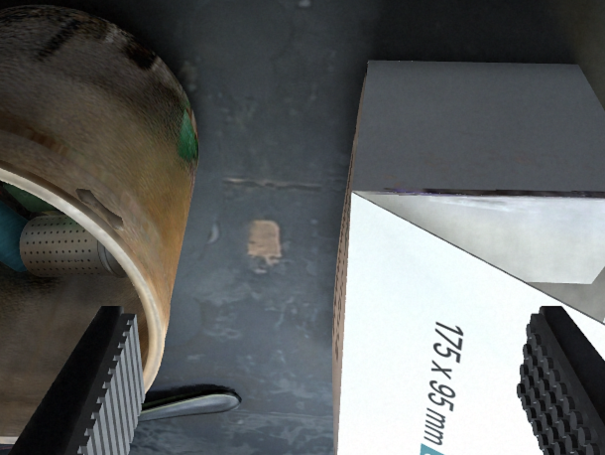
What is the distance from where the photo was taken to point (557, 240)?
10.55 inches

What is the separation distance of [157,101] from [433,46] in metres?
0.128

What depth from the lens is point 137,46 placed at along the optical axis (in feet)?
1.075

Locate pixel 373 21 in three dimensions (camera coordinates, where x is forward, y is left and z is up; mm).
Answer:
(331, -32, 92)

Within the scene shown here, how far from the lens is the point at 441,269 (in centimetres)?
25.0

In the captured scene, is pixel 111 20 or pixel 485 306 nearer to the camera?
pixel 485 306

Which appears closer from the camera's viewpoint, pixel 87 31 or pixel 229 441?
pixel 87 31

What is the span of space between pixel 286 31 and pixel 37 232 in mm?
150

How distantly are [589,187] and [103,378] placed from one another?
19.2 centimetres

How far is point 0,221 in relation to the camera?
35.2 cm

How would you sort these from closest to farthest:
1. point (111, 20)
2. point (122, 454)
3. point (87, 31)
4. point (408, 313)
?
point (122, 454) < point (408, 313) < point (87, 31) < point (111, 20)

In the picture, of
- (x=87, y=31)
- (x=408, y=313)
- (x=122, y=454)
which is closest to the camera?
(x=122, y=454)

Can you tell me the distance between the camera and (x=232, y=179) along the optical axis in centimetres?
38.3

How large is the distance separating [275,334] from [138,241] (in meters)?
0.213

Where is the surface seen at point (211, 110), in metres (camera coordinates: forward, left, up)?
(0.360, 0.044, 0.057)

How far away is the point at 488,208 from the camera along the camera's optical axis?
0.260 metres

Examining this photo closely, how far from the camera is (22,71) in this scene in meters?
0.270

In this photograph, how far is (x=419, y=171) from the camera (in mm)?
269

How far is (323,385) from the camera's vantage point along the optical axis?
0.478 metres

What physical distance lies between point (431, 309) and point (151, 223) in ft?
0.348

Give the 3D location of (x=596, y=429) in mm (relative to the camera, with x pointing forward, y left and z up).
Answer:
(122, -49, -33)

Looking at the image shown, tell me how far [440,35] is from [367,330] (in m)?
0.139

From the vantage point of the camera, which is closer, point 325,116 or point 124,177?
point 124,177
